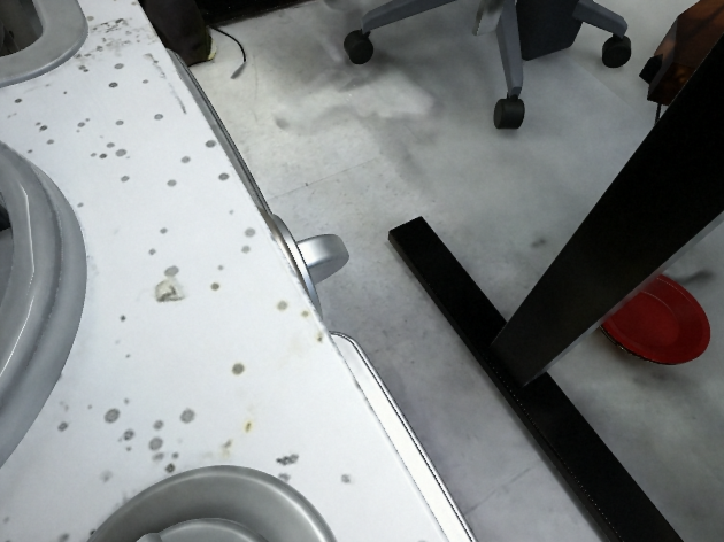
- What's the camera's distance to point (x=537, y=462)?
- Somewhere near 24.9 inches.
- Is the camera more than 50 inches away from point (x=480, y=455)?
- Nope
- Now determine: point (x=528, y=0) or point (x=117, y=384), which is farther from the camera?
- Point (x=528, y=0) sits farther back.
